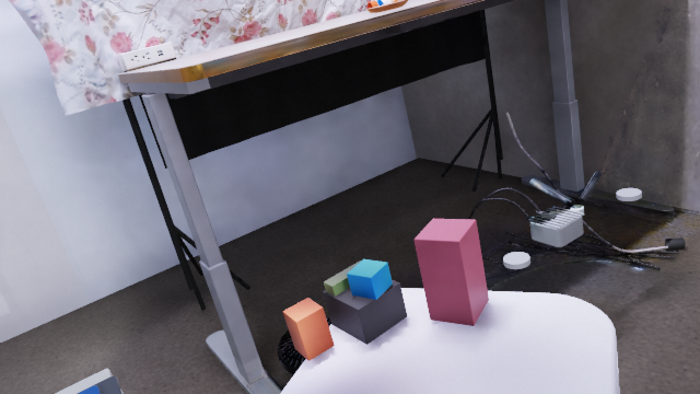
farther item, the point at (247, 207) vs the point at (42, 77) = point at (247, 207)
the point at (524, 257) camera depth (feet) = 4
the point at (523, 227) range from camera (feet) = 6
